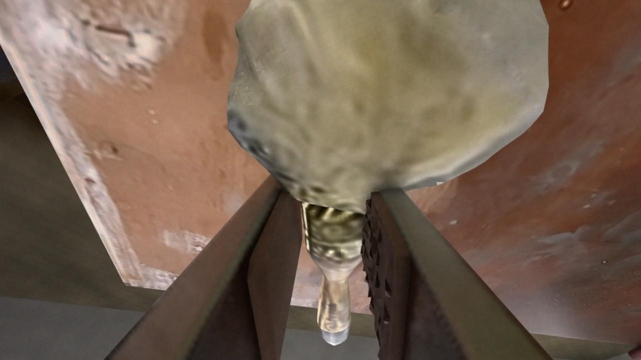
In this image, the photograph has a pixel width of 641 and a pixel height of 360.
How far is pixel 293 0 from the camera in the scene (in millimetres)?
40

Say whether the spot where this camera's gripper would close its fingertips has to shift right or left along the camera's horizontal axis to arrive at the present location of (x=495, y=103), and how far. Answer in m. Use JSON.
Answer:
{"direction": "right", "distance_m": 0.027}

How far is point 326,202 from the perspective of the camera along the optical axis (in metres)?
0.06

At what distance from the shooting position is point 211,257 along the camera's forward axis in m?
0.04

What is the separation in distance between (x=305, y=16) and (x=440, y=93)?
2.5cm

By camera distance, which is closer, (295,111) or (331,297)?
(295,111)

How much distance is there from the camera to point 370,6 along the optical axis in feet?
0.13

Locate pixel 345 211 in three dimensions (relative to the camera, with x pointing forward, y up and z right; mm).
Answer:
(70, -8, 6)

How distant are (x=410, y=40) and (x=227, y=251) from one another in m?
0.04

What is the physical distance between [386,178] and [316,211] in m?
0.02

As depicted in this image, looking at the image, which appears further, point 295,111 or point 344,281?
point 344,281

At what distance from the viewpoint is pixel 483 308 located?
2.7cm

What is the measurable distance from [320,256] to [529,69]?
0.07m

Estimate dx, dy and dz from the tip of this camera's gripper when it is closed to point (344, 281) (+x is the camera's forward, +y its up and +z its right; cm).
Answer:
(1.6, -3.1, 0.6)

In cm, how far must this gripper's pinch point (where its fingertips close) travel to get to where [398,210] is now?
4.0

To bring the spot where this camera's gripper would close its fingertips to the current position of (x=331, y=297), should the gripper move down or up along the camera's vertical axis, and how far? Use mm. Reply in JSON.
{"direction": "down", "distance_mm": 40}

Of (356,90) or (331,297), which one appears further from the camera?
(331,297)

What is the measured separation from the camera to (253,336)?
0.04 metres

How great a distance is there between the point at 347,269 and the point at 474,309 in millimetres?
63

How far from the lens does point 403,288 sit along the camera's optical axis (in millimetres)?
39

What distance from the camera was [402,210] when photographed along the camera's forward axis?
4.9 cm

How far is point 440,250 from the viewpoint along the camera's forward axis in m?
0.04

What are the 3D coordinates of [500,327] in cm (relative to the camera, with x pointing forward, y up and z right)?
(2.5, -1.4, 1.7)

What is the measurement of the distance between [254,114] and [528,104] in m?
0.05

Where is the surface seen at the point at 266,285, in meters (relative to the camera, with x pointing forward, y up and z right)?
(0.041, -0.016, -0.008)
